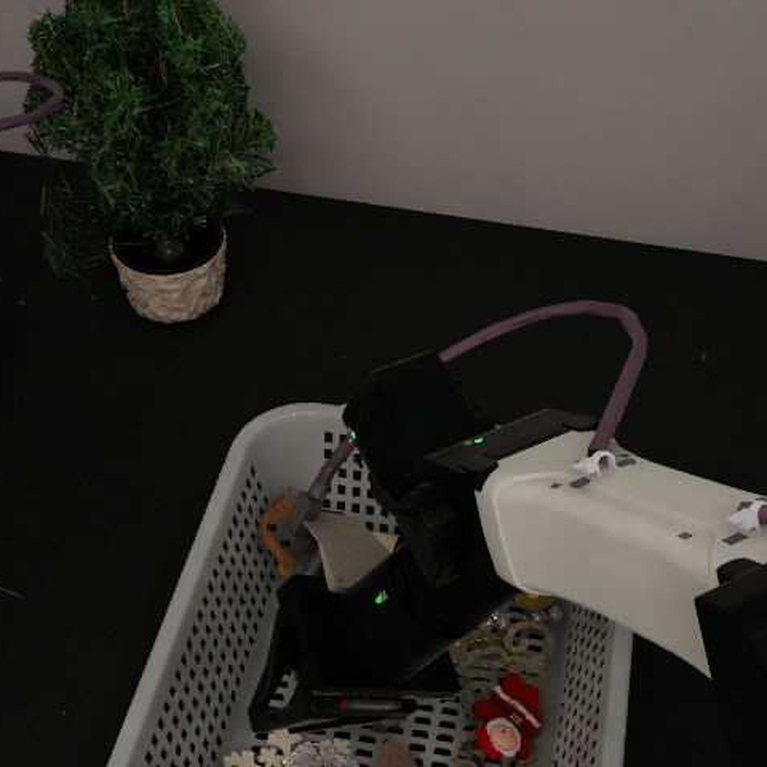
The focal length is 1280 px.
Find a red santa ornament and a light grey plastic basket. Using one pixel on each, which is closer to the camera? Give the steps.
Red santa ornament: at (507, 732), depth ≈ 78.5 cm
Light grey plastic basket: at (293, 432), depth ≈ 86.7 cm
Depths: 78.5 < 86.7
Closer to the camera: red santa ornament
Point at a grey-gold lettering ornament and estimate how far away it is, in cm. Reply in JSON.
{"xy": [544, 663], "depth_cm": 84.5}
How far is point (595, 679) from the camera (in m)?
0.754
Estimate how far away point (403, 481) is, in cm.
63.9
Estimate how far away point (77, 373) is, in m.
1.028
